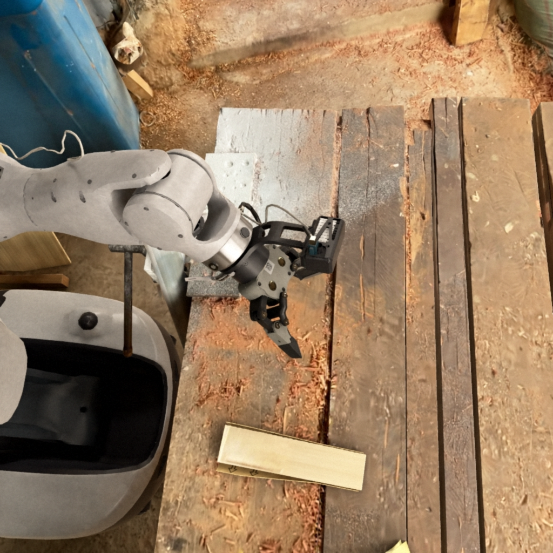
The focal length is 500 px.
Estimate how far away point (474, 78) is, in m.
1.85
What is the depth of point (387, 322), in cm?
80.9
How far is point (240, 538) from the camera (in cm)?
72.5
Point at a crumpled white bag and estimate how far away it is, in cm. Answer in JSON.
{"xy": [134, 48], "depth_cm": 167.7}
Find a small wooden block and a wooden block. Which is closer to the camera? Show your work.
Small wooden block: at (140, 91), depth ≈ 188.9 cm
Wooden block: at (245, 452), depth ≈ 73.9 cm
Depths: 73.9 < 188.9
Closer: wooden block
